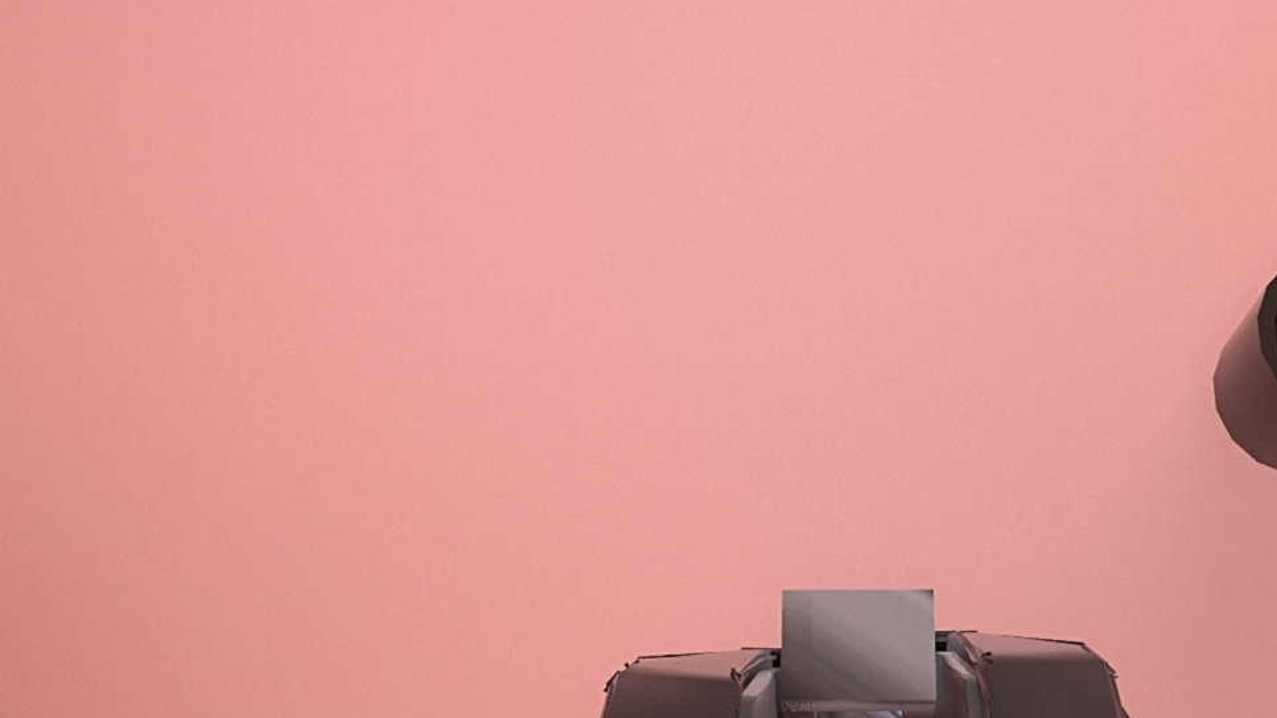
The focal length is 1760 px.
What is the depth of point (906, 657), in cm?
11.4
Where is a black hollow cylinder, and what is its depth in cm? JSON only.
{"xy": [1276, 384], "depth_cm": 13.9}
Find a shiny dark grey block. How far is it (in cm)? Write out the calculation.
Pixel: (845, 686)
Opposite edges: (780, 672), (936, 672)
Size in the image = 936 - 780 = 156 px
True size ~ 1.0 cm
Distance = focal length * true size / size in the image = 1760 * 1.0 / 156 = 11.3 cm
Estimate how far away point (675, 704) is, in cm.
9.1
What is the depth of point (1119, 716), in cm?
8.8
